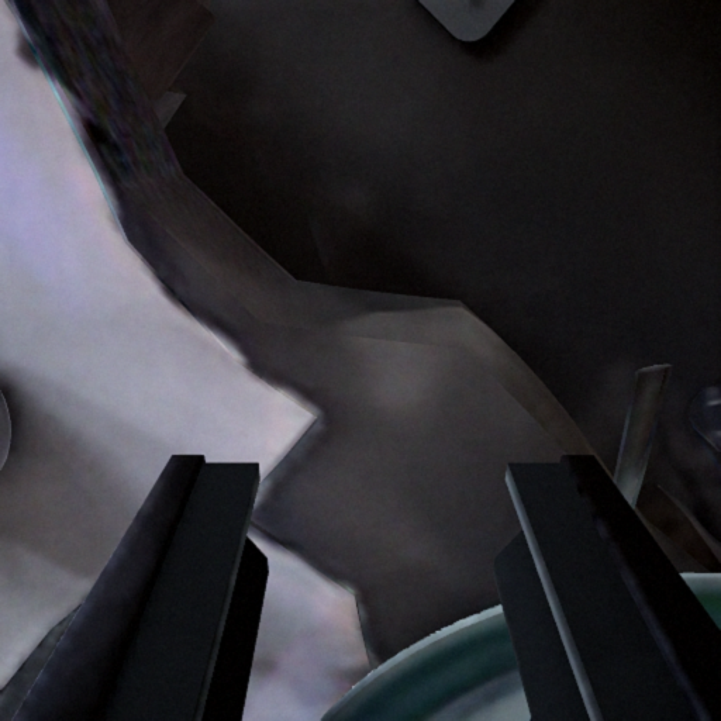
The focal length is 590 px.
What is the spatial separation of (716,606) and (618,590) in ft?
0.413

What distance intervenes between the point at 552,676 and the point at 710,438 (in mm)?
863

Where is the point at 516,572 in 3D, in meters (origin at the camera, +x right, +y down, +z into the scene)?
(0.021, 0.029, 0.081)

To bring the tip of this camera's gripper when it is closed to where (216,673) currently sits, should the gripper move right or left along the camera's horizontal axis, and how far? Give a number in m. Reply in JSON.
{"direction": "left", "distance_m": 0.019}

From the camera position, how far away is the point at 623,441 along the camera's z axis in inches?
5.20

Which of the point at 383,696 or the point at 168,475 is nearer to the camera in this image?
the point at 168,475

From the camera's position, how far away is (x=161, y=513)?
0.069 metres

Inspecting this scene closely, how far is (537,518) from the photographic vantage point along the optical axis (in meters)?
0.070

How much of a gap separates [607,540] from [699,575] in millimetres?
110

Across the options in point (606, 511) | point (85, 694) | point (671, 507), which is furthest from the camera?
point (671, 507)

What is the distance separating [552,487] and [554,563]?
0.044 feet

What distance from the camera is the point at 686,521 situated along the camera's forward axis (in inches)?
31.61

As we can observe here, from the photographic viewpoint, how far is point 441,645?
162mm

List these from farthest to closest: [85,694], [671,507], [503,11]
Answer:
[671,507]
[503,11]
[85,694]

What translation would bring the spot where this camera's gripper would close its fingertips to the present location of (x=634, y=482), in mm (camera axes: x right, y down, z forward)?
(61, 6, 54)

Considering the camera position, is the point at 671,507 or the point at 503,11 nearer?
the point at 503,11

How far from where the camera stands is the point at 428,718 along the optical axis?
185mm

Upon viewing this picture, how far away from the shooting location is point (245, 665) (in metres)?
0.071

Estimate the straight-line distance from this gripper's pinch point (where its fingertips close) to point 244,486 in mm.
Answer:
21

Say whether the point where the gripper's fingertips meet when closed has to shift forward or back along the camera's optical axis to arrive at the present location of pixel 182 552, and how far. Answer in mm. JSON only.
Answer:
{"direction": "back", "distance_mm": 19}

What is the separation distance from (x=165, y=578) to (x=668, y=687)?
0.048m

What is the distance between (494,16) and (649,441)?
69.7cm

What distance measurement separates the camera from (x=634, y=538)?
6.5 cm

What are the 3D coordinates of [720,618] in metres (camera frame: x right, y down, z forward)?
(0.098, 0.070, 0.160)

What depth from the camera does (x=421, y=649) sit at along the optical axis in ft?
0.529

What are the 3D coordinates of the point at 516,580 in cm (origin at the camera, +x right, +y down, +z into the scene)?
(2.1, 3.0, 8.0)
